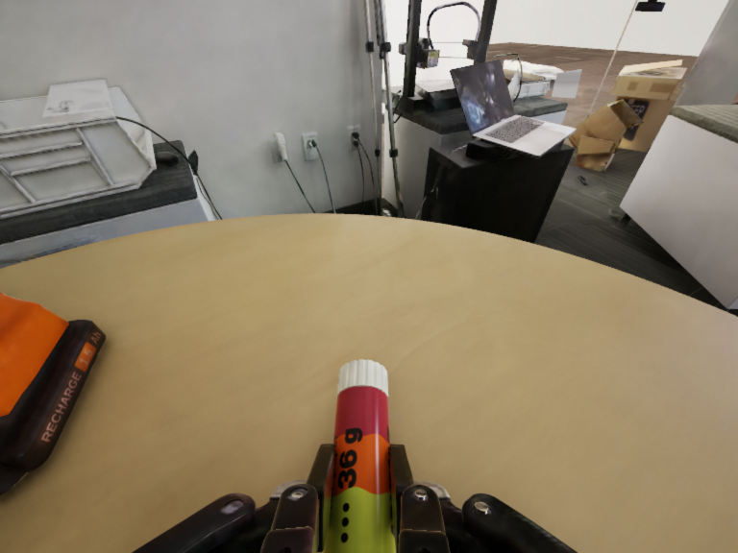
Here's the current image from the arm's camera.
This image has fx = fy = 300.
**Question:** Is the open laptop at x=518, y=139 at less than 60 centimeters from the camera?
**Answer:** No.

